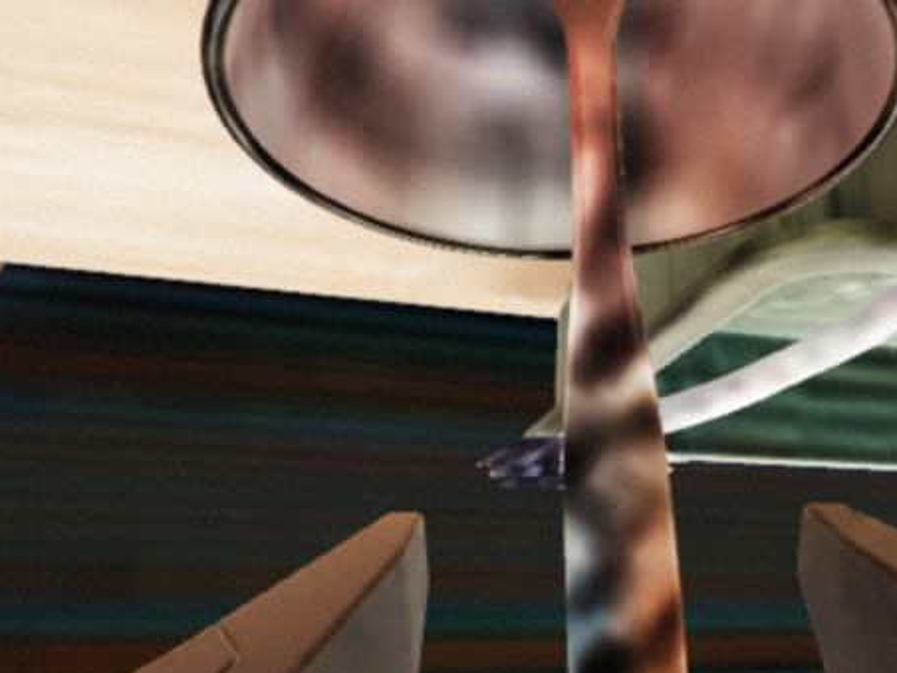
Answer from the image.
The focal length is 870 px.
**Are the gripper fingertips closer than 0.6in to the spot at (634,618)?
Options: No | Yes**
No

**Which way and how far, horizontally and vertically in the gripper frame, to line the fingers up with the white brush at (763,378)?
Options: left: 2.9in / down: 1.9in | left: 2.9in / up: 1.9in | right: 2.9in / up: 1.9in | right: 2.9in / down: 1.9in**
right: 2.9in / down: 1.9in

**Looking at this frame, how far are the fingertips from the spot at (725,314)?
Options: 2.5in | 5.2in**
5.2in

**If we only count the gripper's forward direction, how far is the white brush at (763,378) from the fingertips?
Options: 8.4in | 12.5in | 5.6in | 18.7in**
8.4in

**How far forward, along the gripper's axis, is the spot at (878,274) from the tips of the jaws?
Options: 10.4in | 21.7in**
10.4in

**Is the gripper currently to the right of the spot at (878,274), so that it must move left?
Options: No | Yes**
No

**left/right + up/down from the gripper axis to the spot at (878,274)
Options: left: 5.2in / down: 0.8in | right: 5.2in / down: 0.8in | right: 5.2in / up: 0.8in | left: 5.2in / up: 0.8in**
right: 5.2in / down: 0.8in

